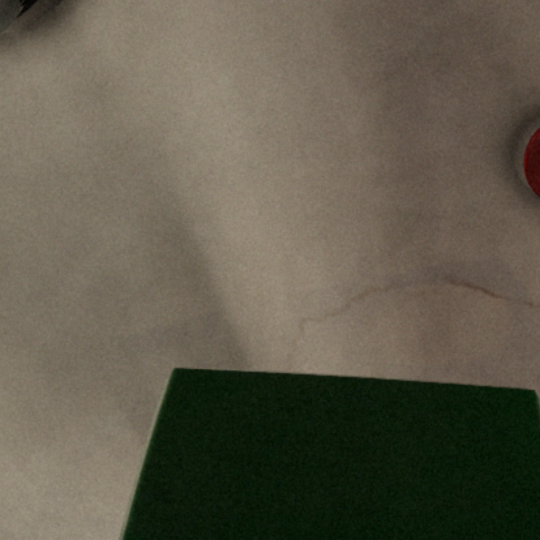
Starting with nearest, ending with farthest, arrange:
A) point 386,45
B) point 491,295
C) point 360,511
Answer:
point 360,511 → point 386,45 → point 491,295

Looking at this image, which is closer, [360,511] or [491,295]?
[360,511]

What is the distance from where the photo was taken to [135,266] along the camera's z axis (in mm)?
131

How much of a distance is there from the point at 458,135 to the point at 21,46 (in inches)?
3.99

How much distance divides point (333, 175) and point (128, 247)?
0.174 ft

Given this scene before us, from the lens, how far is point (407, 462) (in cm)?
3.0

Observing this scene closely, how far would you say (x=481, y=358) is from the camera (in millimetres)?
138

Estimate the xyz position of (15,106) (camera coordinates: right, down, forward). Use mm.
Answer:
(-61, -43, 112)

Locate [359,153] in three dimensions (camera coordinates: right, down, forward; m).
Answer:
(0.019, -0.027, 0.115)

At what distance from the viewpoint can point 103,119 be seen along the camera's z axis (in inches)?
4.48

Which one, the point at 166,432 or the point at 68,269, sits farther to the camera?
the point at 68,269

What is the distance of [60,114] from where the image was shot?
0.371ft

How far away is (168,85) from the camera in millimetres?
110

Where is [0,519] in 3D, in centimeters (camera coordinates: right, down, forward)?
(-12.5, 10.0, 19.0)

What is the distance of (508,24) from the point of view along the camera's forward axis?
0.320 feet

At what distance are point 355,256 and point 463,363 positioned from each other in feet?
0.16

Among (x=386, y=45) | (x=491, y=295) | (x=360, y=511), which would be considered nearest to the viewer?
(x=360, y=511)

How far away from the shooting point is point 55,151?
0.385 feet

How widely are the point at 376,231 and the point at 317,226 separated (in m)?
0.01

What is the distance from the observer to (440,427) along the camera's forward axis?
0.103 feet

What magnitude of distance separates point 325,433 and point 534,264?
11.3 cm

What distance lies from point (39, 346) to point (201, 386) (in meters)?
0.13

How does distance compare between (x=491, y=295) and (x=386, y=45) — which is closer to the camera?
(x=386, y=45)
